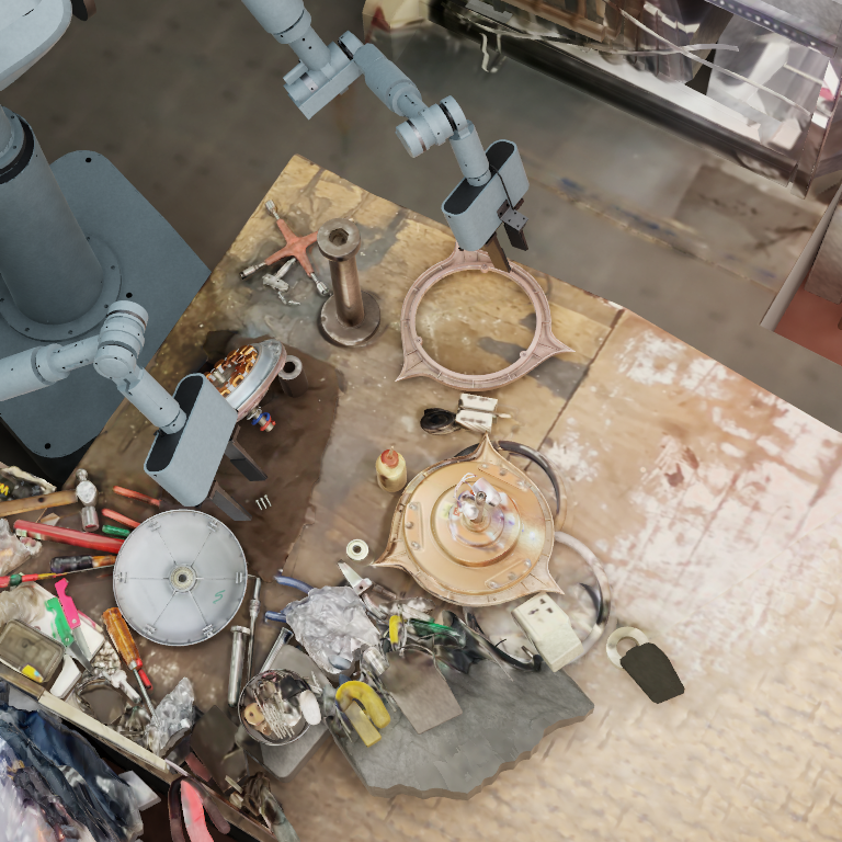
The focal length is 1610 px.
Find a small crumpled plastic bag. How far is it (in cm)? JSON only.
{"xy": [178, 720], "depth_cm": 231.3}
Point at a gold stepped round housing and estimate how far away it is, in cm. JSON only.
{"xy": [468, 505], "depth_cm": 231.9}
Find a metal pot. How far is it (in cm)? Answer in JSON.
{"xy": [293, 687], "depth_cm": 222.3}
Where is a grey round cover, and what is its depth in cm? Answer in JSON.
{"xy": [175, 582], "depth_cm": 240.5}
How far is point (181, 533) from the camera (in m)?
2.42
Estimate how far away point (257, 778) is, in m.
2.26
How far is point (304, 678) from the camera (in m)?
2.31
